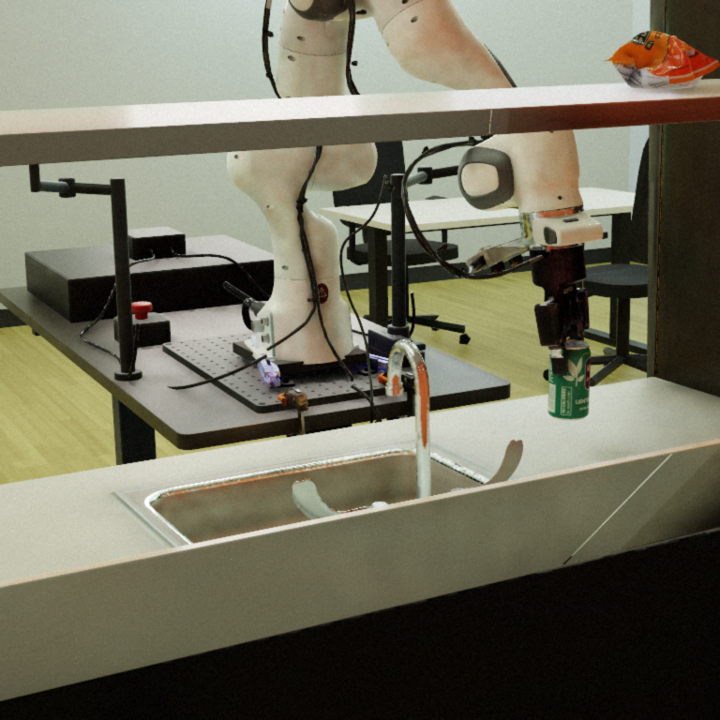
Operator: What is the distance between the camera and the faucet spout at pixel x=425, y=435?
[A] 0.9 meters [B] 1.5 meters
Robot: B
Operator: Which of these is closer to the viewer: the green soda can at pixel x=570, y=384 or the spot at x=236, y=589?
[A] the spot at x=236, y=589 [B] the green soda can at pixel x=570, y=384
Robot: A
Operator: depth of the spot at x=273, y=234
[A] 10.3 meters [B] 4.8 meters [C] 2.2 meters
Robot: C
Operator: Need the farther of the spot at x=212, y=411 and the spot at x=182, y=274 from the camera.
[A] the spot at x=182, y=274 [B] the spot at x=212, y=411
Robot: A
Operator: Find the real distance, not the image one, between the faucet spout at pixel x=425, y=435 and the green soda can at pixel x=570, y=384.
[A] 0.2 meters [B] 1.8 meters [C] 0.4 meters [D] 0.9 meters
Robot: C
Operator: Looking at this photo, is the spot at x=680, y=642 or the spot at x=180, y=361 farther from where the picture was taken?
[A] the spot at x=180, y=361 [B] the spot at x=680, y=642
Robot: A
Operator: does the spot at x=325, y=465 sit further than 5 meters away from the lens
[A] No [B] Yes
Robot: A
